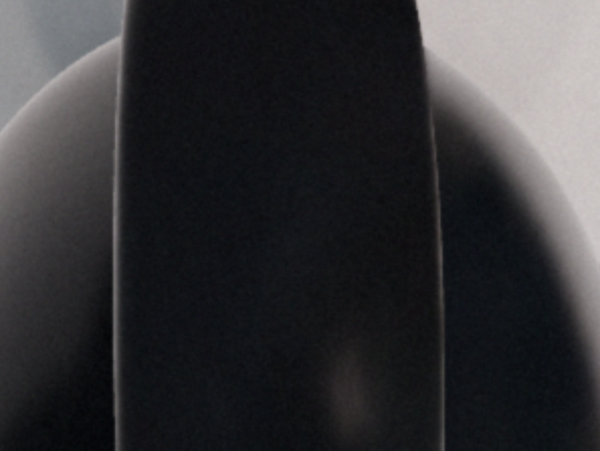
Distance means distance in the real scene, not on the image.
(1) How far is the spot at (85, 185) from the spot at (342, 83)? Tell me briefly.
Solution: Just about 11.0 centimetres.
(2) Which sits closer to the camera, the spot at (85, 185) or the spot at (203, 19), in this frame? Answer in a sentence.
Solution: The spot at (203, 19) is nearer the lens.
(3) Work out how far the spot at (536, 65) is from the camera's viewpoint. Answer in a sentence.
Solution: That's 39.7 centimetres.
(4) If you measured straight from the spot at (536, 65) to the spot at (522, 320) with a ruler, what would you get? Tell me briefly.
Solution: roughly 18.0 centimetres
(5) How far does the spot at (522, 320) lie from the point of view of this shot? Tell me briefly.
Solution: Approximately 23.0 centimetres.
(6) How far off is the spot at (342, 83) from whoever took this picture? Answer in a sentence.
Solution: It's roughly 14.9 centimetres from the lens.
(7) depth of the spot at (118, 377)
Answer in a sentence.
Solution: That's 14.8 centimetres.
